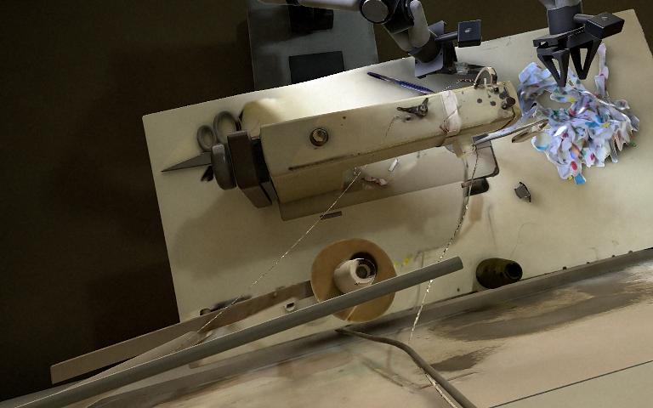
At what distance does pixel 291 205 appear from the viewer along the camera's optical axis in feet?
2.927

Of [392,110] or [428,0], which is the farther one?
[428,0]

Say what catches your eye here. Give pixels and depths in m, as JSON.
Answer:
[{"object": "printed fabric strip", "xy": [601, 91], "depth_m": 0.943}, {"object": "thread stand", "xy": [371, 298], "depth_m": 0.235}, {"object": "dark grey shears", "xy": [204, 159], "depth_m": 0.896}, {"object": "cream sewing machine", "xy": [292, 150], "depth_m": 0.684}, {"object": "olive green thread cone", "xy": [492, 275], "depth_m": 0.807}]

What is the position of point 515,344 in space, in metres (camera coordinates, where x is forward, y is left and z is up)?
(0.555, -0.246, -0.183)

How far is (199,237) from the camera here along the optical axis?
0.877m

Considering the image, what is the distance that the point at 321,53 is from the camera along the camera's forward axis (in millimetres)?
1571

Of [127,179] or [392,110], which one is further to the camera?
[127,179]

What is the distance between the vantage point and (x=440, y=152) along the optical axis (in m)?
0.919

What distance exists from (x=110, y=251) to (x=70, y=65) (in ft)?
2.602

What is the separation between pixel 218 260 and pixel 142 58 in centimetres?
127.5

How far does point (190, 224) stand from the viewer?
0.881 meters

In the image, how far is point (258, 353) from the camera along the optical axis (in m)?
1.078

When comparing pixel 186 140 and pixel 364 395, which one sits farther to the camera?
pixel 186 140

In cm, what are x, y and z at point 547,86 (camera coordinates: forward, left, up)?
(94.2, -48.7, 26.0)

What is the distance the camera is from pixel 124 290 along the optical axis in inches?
63.67

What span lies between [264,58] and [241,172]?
102.8 centimetres

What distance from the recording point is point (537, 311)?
2.350 ft

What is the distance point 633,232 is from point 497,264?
351mm
